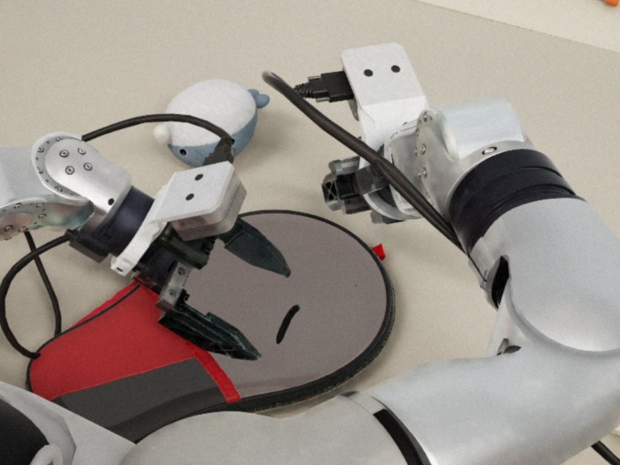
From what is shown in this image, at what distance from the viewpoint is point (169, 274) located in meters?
0.695

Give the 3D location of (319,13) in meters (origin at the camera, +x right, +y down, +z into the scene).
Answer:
(0.010, -0.226, 1.033)

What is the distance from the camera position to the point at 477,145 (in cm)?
52.1

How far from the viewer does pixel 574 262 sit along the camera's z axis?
0.442 m

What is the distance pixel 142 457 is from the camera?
35.5cm

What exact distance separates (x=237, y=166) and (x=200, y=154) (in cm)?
5.1

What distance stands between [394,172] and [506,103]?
72mm

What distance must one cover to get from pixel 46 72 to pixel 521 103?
453 millimetres

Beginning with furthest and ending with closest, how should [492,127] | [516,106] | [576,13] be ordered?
[576,13]
[516,106]
[492,127]

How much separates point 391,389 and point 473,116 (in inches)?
7.64

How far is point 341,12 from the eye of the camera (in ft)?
3.398

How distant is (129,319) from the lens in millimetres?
734

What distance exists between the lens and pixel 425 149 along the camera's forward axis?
21.07 inches

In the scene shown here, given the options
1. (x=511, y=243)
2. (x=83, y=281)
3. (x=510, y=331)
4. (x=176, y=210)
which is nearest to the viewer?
(x=510, y=331)

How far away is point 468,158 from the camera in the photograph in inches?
20.00

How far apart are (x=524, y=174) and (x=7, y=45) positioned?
644 millimetres

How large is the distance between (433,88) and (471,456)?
0.637 meters

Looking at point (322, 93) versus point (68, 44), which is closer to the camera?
point (322, 93)

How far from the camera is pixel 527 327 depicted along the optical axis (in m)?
0.427

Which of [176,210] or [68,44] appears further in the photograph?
[68,44]

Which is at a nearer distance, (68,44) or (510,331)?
(510,331)

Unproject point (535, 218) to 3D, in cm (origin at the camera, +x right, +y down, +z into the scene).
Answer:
(10.6, -0.7, 46.5)

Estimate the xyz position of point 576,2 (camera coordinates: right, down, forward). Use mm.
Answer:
(289, -249, 1070)
